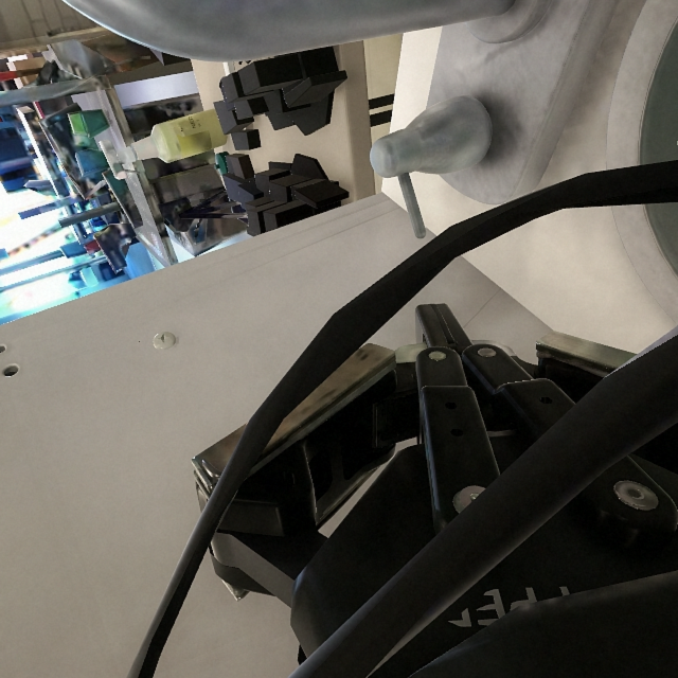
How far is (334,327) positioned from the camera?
0.204 feet

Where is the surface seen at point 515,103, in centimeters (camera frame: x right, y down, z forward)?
(6.5, -8.6, 17.1)

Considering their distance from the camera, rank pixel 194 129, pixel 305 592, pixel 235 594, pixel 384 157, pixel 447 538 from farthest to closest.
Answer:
pixel 194 129 → pixel 384 157 → pixel 235 594 → pixel 305 592 → pixel 447 538

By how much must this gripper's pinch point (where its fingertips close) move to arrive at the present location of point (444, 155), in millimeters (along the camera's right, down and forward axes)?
(6, -64, 2)

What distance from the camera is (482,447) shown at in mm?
85

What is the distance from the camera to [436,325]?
14.8 centimetres

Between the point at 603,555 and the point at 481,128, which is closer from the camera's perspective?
the point at 603,555

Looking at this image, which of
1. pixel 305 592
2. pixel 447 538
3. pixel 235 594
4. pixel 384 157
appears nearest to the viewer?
pixel 447 538

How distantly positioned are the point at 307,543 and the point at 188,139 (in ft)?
3.753

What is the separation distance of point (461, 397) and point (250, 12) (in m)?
0.099

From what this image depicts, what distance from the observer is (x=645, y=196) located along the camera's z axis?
0.071m

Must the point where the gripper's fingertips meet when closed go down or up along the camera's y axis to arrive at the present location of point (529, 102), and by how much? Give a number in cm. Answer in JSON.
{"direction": "up", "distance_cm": 8.0}

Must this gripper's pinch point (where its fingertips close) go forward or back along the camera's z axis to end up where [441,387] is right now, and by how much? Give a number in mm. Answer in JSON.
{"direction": "back", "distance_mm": 68}

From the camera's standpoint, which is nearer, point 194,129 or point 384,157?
point 384,157

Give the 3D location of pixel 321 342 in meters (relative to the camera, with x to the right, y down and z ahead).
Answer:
(-0.002, 0.000, 0.061)

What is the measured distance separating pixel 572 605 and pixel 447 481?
36 millimetres

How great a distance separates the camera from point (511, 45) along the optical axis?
163 millimetres

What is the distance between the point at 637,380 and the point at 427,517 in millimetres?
62

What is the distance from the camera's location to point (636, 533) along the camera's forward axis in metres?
0.069

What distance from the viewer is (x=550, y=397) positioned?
0.097 m

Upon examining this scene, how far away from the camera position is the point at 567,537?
0.073 m

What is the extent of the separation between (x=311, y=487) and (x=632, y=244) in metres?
0.151

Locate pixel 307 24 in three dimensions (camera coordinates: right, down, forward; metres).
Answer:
(-0.008, -0.077, 0.115)

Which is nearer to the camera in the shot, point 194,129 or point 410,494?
point 410,494

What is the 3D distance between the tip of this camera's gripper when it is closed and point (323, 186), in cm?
64.8

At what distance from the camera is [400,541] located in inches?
2.98
